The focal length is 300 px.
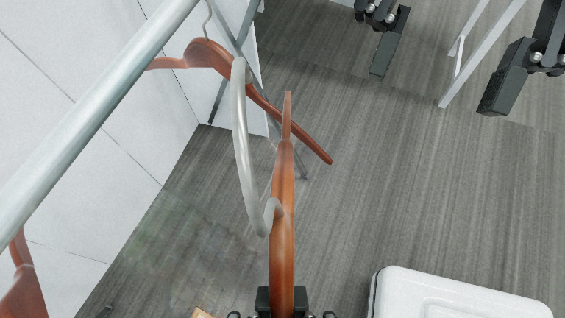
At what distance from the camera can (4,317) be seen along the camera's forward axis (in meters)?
0.252

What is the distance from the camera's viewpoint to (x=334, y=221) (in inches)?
56.82

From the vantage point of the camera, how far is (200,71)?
1.297 metres

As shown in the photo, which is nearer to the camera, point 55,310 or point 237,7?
point 237,7

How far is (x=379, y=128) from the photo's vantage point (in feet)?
5.473

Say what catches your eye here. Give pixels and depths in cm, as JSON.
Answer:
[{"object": "metal clothes rack", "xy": [24, 195], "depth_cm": 21.7}, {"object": "brown wooden hanger", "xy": [284, 188], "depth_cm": 15.6}]

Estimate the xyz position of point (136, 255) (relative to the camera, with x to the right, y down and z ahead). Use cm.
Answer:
(-68.0, 45.0, 140.0)

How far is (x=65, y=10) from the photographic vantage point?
2.663 ft

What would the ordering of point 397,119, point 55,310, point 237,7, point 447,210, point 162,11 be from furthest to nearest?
1. point 397,119
2. point 447,210
3. point 55,310
4. point 237,7
5. point 162,11

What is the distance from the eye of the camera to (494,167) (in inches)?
60.68

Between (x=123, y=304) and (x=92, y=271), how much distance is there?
19.5cm

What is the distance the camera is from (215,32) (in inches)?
42.46

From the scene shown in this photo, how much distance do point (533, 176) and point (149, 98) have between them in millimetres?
1866

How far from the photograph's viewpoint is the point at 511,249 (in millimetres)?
1359

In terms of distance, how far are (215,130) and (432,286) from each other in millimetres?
1262

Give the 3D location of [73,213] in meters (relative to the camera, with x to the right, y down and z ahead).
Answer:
(-0.756, 0.196, 1.090)

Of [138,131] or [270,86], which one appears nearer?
[138,131]

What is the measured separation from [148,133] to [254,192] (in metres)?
1.374
